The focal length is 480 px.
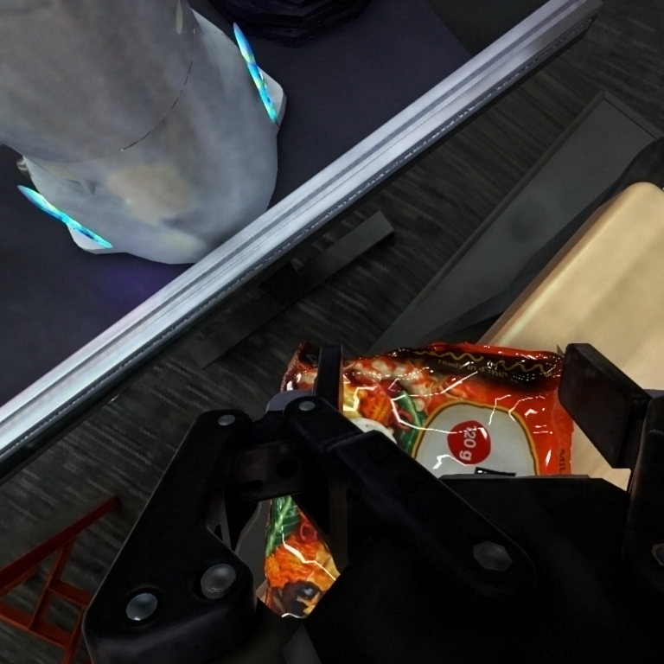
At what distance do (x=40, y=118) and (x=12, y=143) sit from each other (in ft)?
0.113

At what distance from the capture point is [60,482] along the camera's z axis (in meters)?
1.271

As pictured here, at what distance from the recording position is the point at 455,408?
0.685 ft

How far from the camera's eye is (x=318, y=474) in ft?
0.386

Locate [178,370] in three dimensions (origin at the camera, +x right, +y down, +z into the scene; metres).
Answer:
(-0.405, 0.102, 1.274)

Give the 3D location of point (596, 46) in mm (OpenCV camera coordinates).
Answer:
(695, -752, 1269)

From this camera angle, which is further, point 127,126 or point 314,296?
point 314,296

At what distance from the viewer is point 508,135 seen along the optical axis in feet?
4.152

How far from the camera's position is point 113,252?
1.164 ft

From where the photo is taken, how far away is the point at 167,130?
223 millimetres

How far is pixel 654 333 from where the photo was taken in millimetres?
240

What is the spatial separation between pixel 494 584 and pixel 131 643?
4.9 cm

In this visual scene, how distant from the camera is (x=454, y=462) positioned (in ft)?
0.658

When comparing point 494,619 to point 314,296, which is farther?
point 314,296

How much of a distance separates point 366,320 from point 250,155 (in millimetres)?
954

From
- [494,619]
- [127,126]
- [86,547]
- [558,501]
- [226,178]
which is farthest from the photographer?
[86,547]

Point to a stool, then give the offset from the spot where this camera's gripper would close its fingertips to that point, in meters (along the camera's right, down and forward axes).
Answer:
(72, 594), offset (-0.607, 0.564, 0.885)

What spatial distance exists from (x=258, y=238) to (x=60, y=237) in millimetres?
155
